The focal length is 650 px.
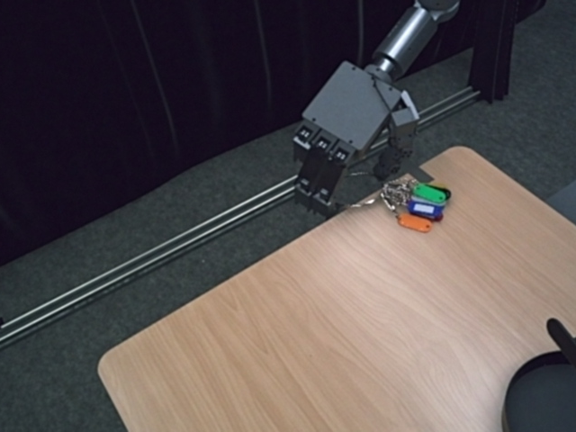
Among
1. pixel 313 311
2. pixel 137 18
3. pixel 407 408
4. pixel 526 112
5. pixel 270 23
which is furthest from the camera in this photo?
pixel 526 112

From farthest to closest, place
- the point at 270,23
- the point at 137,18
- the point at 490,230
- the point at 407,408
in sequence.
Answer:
the point at 270,23, the point at 137,18, the point at 490,230, the point at 407,408

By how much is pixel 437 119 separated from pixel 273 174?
1.744ft

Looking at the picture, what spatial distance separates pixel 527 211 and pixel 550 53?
4.885 feet

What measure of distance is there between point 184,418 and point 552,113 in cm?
161.7

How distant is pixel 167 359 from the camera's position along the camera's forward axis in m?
0.777

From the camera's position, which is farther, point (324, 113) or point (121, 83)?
point (121, 83)

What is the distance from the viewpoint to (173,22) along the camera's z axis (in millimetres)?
1521

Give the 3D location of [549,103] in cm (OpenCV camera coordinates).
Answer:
(80.5, -34.5, 197.5)

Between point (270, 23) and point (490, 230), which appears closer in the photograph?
point (490, 230)

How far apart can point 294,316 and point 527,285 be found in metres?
0.288

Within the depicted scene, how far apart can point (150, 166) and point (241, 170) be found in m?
0.277

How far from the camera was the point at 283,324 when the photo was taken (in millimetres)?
791

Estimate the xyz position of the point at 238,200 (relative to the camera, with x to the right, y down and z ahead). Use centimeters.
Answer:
(-14.0, -4.5, 185.2)

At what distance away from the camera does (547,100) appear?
198.7 centimetres

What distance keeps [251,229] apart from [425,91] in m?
0.761

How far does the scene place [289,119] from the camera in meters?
1.984

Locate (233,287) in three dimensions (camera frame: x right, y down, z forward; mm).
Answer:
(-70, 92, 836)

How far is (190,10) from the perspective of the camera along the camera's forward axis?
1.533 metres

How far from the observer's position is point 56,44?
1.415m

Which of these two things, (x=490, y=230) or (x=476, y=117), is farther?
(x=476, y=117)

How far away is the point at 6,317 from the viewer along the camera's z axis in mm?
1672

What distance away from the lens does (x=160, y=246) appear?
1.717 metres
